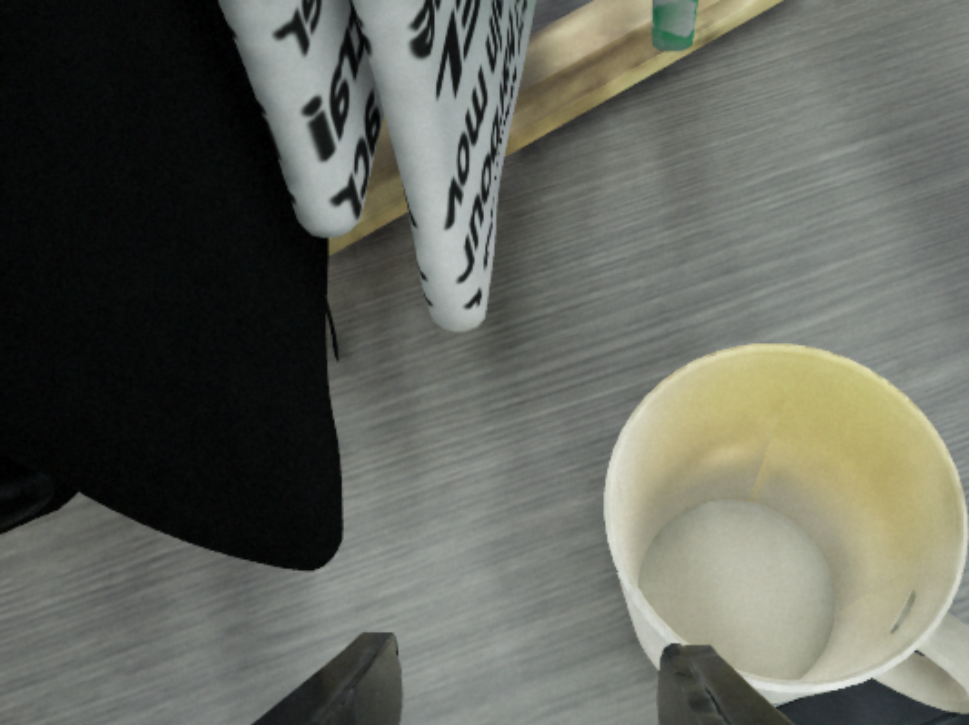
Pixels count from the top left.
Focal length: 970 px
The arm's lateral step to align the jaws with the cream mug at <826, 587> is 82 mm right.
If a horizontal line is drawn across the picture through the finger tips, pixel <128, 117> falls above it.
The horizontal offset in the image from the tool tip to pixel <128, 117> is 55 mm left.
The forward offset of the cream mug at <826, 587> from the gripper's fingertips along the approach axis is 124 mm.
